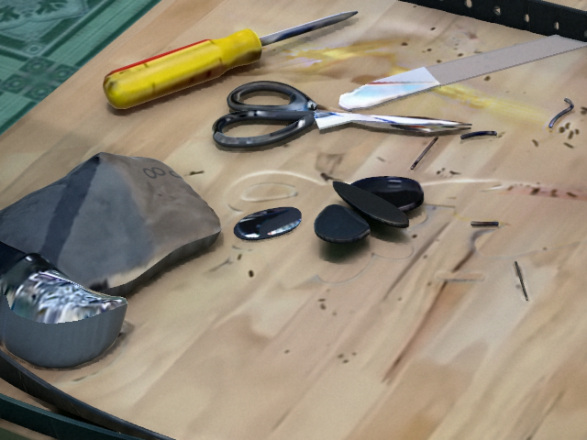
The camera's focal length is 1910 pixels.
### In the actual world, pixel x=193, y=68 is how far from the black handled scissors seen at x=307, y=116?
0.3 ft

### Estimate how far from the lens the dark flat disc seen at x=352, y=225 is.
3.7 ft

### The black handled scissors seen at x=307, y=116 and the long black belt strap seen at x=61, y=427: which of them is farther from the lens?
the black handled scissors

### What's the camera's distance to the flat translucent strip seen at x=488, y=66?
4.2 ft

### Judging from the image, how far is the flat translucent strip seen at x=488, y=66 from the long black belt strap seen at x=61, y=427?
1.4 ft

### how far away is pixel x=229, y=53 from the dark flat disc seen at x=352, y=225
0.7 ft

### Nearer to camera: pixel x=86, y=291, or pixel x=102, y=42?
pixel x=86, y=291

